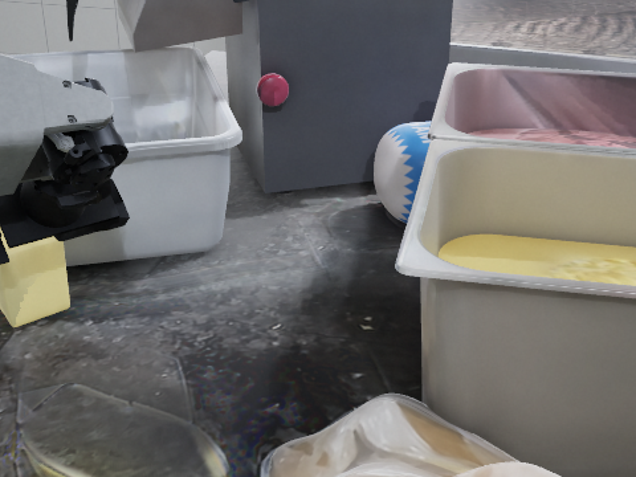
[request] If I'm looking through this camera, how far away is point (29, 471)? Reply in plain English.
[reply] It's roughly 74 cm from the lens.
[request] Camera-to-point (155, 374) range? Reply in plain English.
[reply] About 86 cm from the camera.
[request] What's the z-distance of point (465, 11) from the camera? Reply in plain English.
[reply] Looks like 212 cm.
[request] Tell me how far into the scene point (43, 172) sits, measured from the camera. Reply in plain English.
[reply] 72 cm, roughly.
